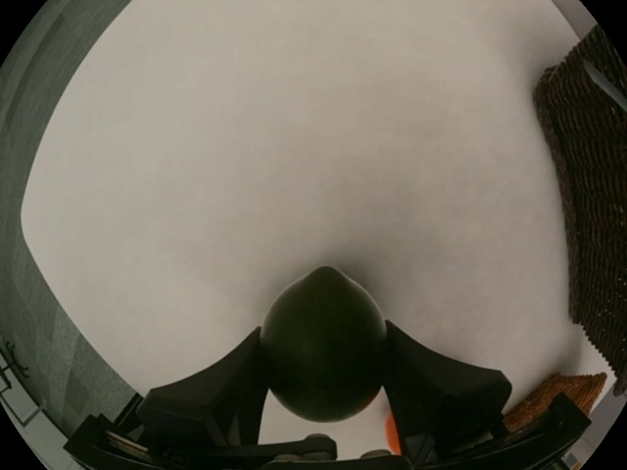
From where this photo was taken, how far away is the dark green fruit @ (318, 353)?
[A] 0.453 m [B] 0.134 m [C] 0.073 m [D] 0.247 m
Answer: C
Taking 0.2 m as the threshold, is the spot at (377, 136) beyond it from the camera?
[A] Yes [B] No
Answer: B
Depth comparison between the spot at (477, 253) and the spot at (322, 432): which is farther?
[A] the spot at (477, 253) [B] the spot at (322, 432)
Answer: B
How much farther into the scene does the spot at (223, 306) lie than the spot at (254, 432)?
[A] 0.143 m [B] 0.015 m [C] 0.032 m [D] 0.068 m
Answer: D
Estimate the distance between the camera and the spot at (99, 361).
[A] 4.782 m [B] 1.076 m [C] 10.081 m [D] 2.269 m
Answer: B
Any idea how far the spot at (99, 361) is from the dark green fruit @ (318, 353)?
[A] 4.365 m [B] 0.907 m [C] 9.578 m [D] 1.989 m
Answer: D
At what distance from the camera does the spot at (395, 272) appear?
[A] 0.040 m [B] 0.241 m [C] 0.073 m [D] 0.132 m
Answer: D
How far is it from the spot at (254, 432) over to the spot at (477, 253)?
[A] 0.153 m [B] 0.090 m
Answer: A
